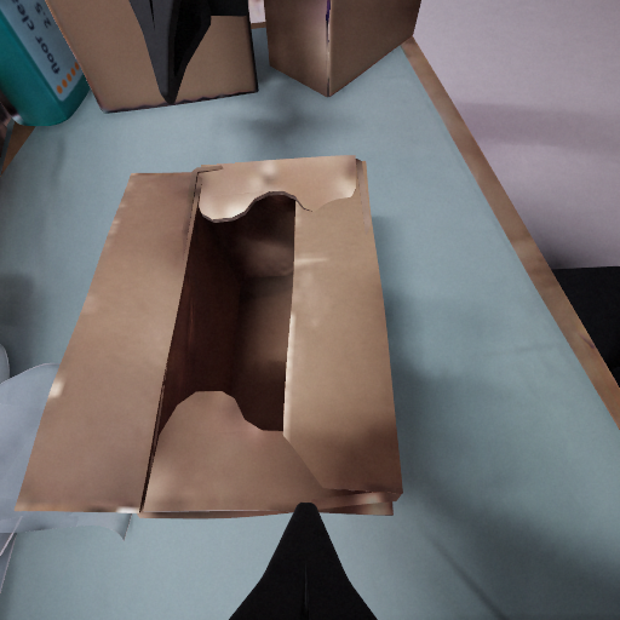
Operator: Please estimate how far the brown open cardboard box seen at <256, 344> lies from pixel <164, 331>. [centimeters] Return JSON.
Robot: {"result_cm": 14.8}
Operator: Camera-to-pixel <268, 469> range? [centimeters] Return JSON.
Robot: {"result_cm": 16.3}
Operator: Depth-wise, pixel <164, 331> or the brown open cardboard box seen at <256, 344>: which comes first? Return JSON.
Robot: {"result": "pixel <164, 331>"}
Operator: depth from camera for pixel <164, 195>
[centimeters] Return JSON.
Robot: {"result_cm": 24.0}
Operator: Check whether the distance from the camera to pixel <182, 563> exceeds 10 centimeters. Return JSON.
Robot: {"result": true}
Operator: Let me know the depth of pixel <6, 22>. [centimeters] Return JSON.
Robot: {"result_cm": 39.9}
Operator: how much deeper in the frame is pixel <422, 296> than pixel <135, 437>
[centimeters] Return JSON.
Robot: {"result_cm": 20.2}
